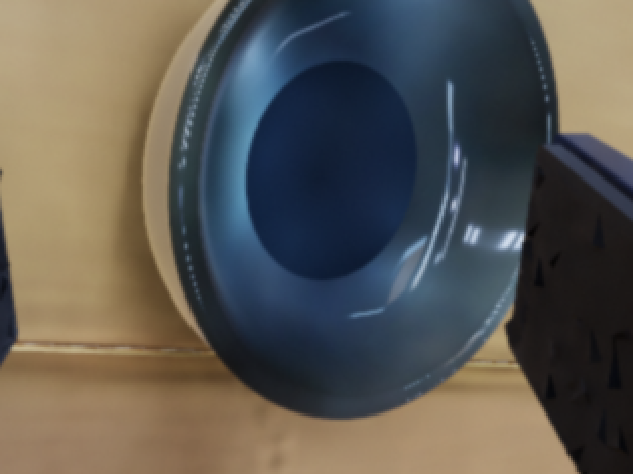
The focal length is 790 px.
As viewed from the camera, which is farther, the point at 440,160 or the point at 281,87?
the point at 440,160

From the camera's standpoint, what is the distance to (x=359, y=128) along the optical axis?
6.49 inches

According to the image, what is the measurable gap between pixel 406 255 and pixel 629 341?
0.110 m

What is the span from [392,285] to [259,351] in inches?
1.79

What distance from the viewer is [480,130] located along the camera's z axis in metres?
0.177

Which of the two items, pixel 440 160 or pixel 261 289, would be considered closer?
pixel 261 289

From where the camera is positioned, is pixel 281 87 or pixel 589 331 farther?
pixel 281 87

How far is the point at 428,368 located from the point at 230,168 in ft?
0.189

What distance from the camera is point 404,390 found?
6.24 inches

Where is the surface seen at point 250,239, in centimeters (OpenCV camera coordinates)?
(-1.3, 0.0, 15.3)

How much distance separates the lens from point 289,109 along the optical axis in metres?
0.154

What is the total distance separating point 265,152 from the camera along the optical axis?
0.152 metres

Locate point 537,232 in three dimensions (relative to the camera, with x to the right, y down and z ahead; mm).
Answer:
(24, 0, 90)

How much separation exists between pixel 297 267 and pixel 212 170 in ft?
0.098

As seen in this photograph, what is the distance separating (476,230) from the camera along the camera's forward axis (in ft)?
0.584

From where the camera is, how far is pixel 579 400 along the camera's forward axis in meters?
0.075

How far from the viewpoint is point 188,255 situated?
0.124 metres
